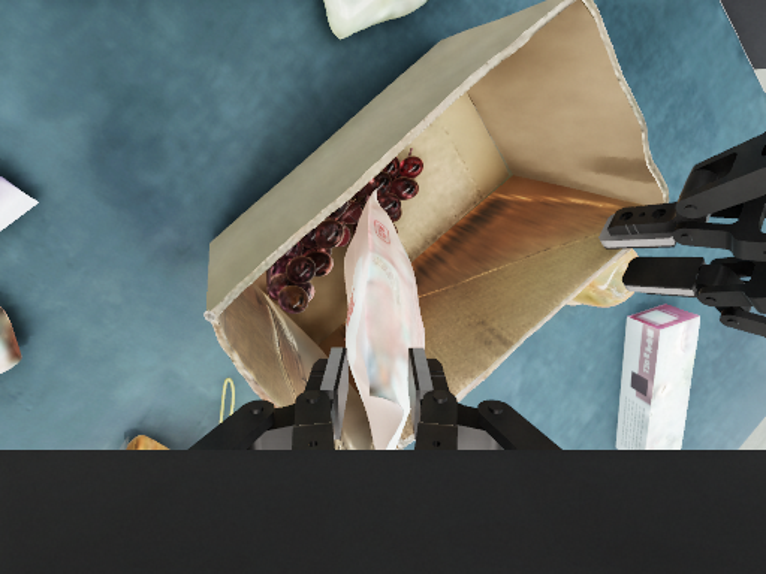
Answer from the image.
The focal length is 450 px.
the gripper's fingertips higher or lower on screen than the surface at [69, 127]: lower
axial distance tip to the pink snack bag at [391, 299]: 4.5 cm
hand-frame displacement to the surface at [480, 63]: 4.7 cm right, 13.0 cm up, 5.6 cm forward
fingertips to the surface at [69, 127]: 25.5 cm
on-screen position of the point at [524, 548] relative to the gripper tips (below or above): below
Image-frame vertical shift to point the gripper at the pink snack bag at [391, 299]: up
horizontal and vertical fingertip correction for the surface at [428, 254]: 4.1 cm right, 0.0 cm up
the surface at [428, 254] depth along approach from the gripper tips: 19.2 cm
